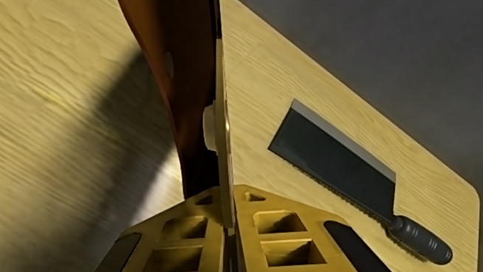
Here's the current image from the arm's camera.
Operator: Forward gap along the gripper's axis between gripper tips and the black cleaver near (343, 173)?
Robot: About 191 mm
Operator: Gripper needs to go left or right to reach the black cleaver near (343, 173)?
Robot: Right
